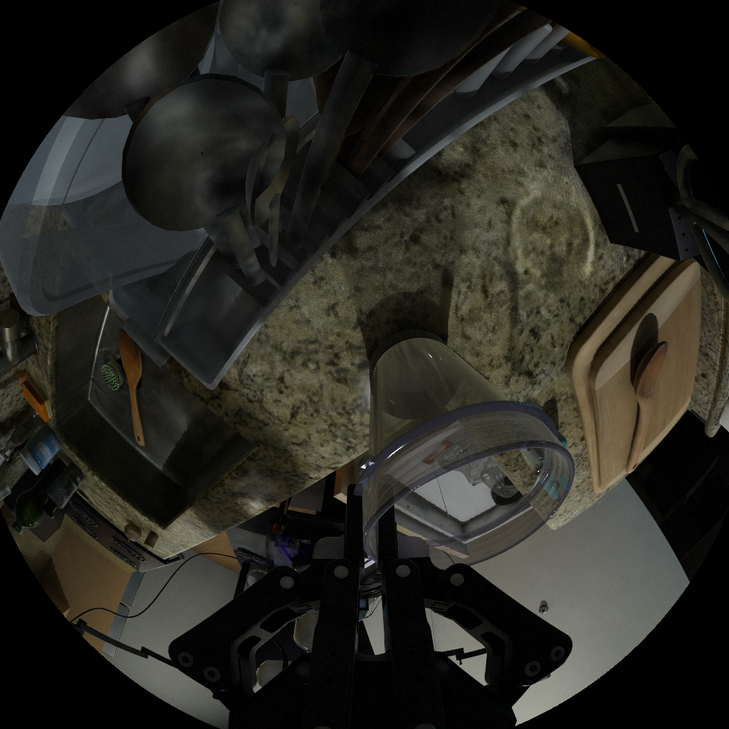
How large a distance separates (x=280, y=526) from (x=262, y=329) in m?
0.50

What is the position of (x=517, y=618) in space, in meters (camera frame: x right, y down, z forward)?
(0.048, 0.080, 0.048)

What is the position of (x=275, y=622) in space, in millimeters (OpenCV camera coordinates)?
(-34, 98, 65)

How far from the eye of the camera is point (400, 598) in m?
0.06

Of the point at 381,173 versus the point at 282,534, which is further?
the point at 282,534

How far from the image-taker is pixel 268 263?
12.8 cm

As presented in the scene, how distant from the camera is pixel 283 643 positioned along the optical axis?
53.1 cm

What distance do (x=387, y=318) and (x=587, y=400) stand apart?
0.28 meters

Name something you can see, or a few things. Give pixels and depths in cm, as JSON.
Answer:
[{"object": "larger wooden chopping board", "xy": [612, 323], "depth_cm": 21.2}, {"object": "clear plastic cup", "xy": [422, 434], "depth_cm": 9.2}, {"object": "wooden spatula", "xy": [133, 371], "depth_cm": 42.4}]

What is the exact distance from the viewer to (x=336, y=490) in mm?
414

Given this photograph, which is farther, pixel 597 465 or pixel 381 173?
pixel 597 465

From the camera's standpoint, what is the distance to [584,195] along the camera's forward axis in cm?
16.9

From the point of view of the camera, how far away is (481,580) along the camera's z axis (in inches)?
2.52

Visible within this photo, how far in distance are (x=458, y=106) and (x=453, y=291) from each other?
153mm

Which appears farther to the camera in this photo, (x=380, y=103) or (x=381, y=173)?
(x=381, y=173)

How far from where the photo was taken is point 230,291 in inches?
6.58

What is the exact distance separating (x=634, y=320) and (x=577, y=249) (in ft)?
0.39

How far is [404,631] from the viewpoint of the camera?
4.9cm
